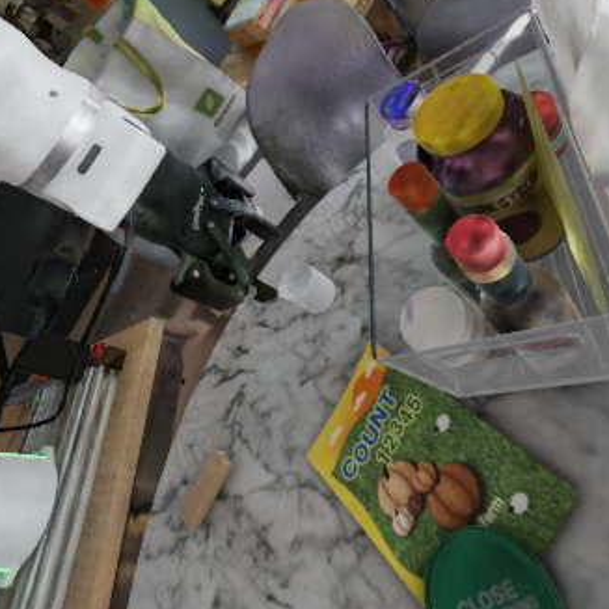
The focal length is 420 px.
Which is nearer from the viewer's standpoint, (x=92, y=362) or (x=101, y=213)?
(x=101, y=213)

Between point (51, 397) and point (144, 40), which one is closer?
point (51, 397)

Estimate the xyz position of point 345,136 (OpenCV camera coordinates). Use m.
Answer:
(0.093, -0.373, 0.868)

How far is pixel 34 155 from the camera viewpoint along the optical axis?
0.26 meters

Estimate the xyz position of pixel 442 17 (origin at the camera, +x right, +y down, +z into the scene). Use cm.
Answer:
(34.8, -72.4, 95.2)

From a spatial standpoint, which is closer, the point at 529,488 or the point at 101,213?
the point at 101,213

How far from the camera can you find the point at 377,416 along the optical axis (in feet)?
1.27

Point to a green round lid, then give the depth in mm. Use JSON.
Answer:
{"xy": [488, 570], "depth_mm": 295}

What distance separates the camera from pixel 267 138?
73.2 cm

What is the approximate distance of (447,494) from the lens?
330mm

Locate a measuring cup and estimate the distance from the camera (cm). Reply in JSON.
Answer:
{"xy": [311, 291], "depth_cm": 45.7}

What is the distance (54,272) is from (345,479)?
11.55 inches

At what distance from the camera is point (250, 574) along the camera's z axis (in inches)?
17.07

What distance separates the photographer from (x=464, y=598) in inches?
11.83

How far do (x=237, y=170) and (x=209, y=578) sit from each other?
1183mm

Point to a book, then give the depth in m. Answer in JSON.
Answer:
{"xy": [457, 466], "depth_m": 0.330}

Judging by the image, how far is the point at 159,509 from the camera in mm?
553

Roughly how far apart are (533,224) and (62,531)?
0.75 meters

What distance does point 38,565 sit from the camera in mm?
671

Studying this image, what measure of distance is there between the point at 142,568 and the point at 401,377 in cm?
39.2
